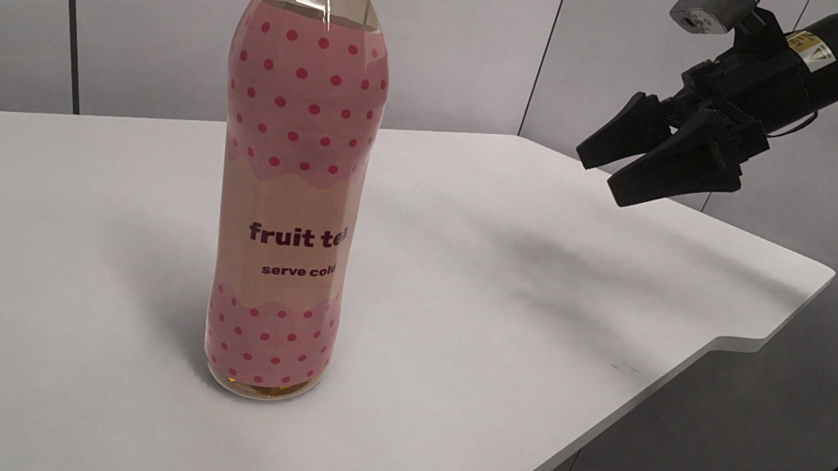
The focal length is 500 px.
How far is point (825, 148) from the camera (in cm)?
73.4
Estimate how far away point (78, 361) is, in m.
0.242
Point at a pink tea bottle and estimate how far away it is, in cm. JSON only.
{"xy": [310, 96], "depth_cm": 18.3}
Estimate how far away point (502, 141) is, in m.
0.994
